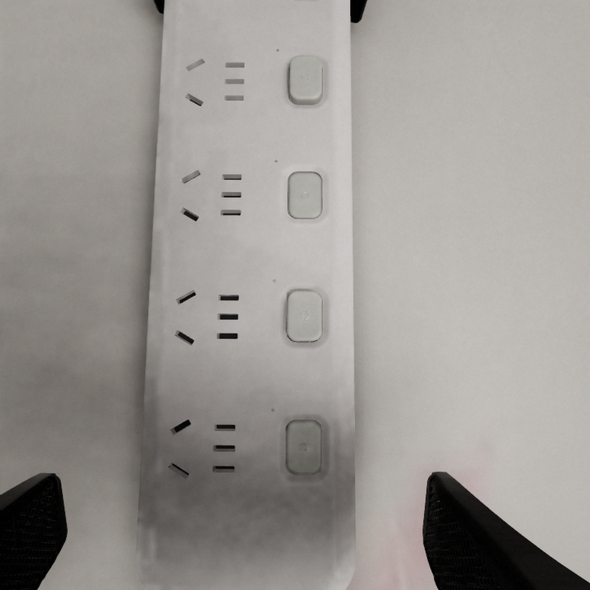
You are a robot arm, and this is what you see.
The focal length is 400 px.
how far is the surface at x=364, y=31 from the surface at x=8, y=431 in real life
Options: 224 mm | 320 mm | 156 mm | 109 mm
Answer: 224 mm
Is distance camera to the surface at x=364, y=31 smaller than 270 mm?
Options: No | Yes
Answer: Yes
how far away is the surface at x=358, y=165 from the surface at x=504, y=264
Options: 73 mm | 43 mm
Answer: 73 mm
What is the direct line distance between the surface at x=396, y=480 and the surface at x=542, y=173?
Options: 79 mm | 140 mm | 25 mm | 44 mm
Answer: 140 mm
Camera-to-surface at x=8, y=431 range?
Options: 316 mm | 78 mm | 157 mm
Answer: 157 mm
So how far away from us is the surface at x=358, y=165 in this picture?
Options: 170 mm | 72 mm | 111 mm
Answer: 170 mm
